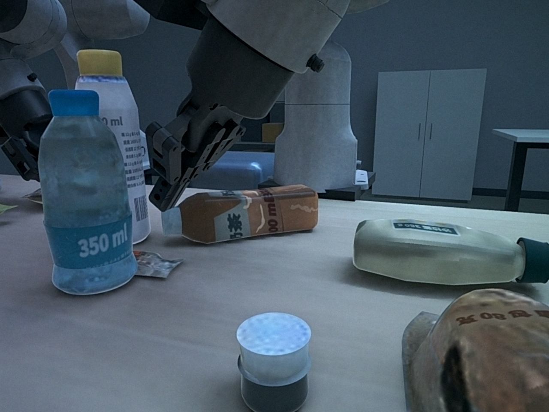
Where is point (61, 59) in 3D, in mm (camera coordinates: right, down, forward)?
(-436, -300, 799)

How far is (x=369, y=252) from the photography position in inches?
12.87

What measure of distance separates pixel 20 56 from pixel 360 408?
66.5 cm

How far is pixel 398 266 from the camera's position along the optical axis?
12.50 inches

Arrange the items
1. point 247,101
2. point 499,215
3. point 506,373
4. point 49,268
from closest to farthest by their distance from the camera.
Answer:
point 506,373
point 247,101
point 49,268
point 499,215

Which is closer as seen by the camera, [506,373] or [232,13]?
[506,373]

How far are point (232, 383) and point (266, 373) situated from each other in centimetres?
4.1

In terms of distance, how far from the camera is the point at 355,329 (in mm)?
265

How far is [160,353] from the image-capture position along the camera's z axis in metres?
0.241

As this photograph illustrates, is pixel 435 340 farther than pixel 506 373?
Yes

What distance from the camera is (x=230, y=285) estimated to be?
33.3cm

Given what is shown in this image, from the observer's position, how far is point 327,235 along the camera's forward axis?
0.459 m

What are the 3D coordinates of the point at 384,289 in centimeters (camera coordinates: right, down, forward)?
(9.1, 6.9, 32.3)

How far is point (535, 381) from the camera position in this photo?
152mm

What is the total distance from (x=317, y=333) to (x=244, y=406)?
7.9 centimetres

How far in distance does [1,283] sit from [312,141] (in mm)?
451

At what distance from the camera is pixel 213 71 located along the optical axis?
10.80 inches
